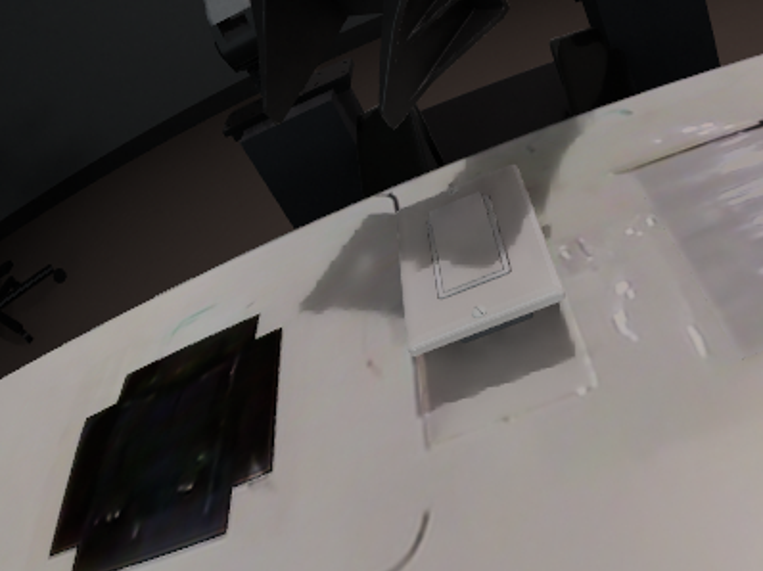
Q: For a 3 cm opening, is the white switch at (516,305) narrow enough? Return a boolean.
A: False
Q: The white switch rocker at (474,250) and the white switch at (516,305): distance?
A: 4.5 cm
